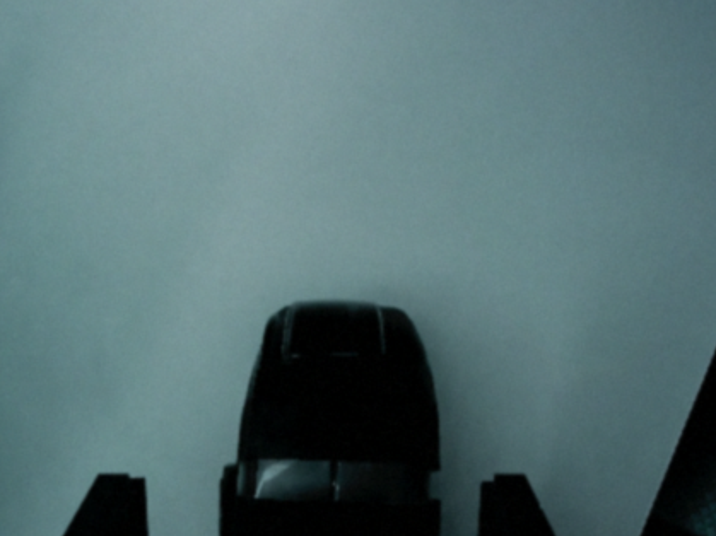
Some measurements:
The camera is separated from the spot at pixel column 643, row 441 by 25 cm.
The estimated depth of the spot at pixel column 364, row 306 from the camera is 20 cm.
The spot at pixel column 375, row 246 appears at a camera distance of 26 cm.
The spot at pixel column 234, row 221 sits 26 cm from the camera.
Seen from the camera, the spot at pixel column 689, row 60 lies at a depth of 27 cm.
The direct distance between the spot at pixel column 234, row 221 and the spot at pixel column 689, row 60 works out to 15 cm.
